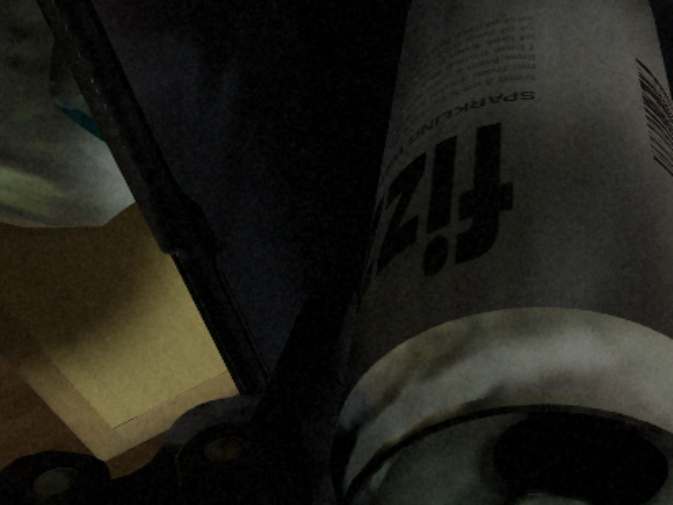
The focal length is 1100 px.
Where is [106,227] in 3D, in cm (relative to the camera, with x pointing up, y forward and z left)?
(1.4, 64.7, 12.1)

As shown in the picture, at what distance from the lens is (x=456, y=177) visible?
0.544 feet

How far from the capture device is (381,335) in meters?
0.150

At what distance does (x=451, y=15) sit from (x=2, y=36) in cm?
29.5

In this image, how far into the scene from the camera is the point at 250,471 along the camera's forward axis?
5.27 inches

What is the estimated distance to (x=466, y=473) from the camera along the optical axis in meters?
0.142

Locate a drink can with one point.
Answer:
[503,389]

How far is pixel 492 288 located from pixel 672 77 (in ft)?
0.714

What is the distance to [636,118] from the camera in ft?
0.588

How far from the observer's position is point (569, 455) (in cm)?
13.7

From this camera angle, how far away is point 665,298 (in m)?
0.144

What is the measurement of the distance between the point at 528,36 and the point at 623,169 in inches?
1.57

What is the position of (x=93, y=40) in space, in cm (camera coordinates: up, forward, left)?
(4.2, 22.9, 4.6)

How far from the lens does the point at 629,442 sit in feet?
0.441
